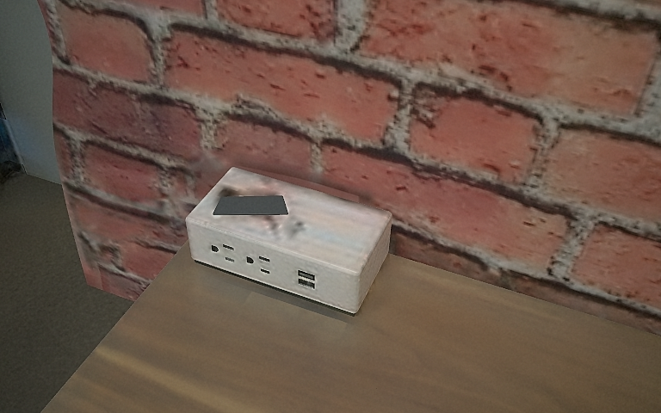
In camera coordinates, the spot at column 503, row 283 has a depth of fifty-two centimetres.
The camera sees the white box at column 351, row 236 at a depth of forty-eight centimetres.
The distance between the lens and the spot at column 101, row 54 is fifty-four centimetres.
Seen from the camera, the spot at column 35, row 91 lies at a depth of one hundred seventy centimetres.
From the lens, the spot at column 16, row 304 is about one hundred fifty-nine centimetres away.
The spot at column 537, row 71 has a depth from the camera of forty centimetres.
